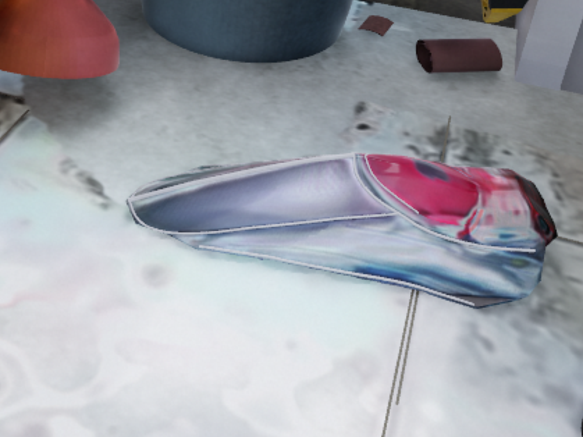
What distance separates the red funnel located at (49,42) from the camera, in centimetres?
81.7 cm
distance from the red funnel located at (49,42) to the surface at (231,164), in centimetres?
19.9 cm
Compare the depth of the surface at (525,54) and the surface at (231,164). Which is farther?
the surface at (525,54)
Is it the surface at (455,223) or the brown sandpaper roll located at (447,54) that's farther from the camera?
the brown sandpaper roll located at (447,54)
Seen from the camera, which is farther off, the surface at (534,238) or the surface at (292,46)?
the surface at (292,46)
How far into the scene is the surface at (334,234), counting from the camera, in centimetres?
77.5 cm
